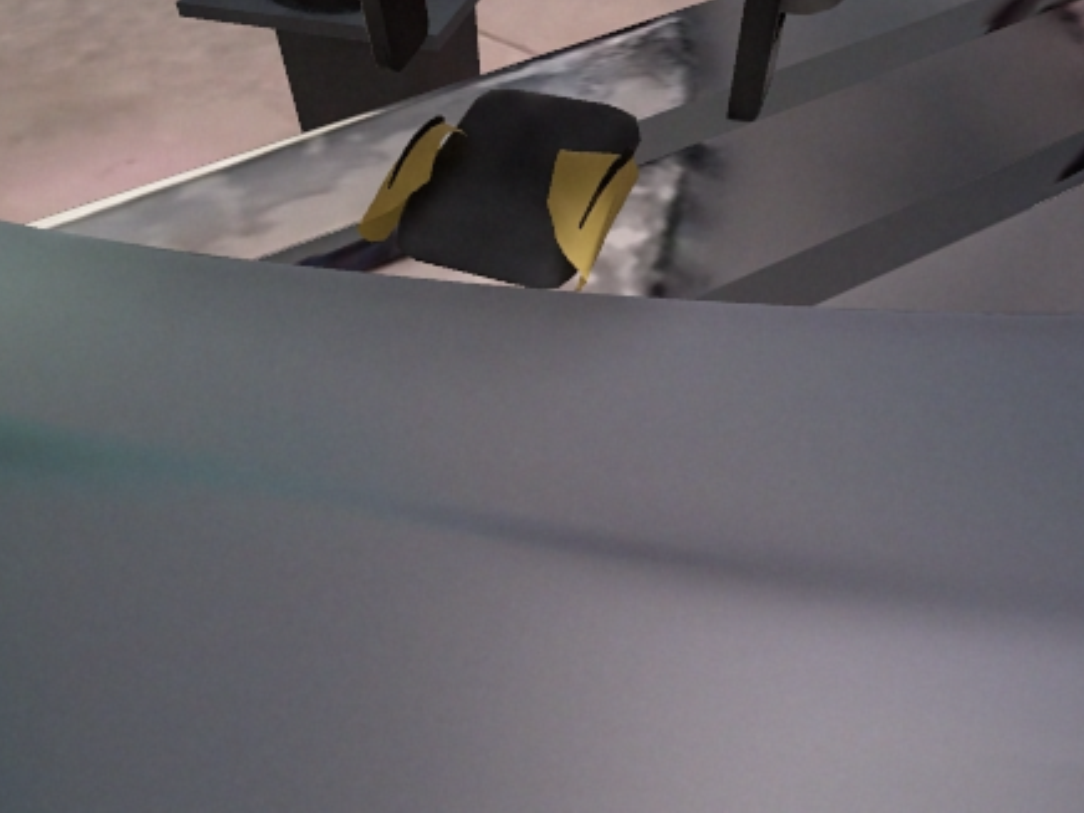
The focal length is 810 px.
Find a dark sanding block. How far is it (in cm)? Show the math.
Pixel: (540, 220)
Endpoints: (400, 154), (621, 209)
Size in pixels = √((621 − 400)² + (209 − 154)²) = 228 px
True size ≈ 6.1 cm
Depth = focal length × true size ÷ size in pixels = 810 × 6.1 ÷ 228 = 21.7 cm
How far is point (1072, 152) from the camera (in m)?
0.24
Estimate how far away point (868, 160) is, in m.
0.23
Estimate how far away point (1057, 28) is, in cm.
27.0
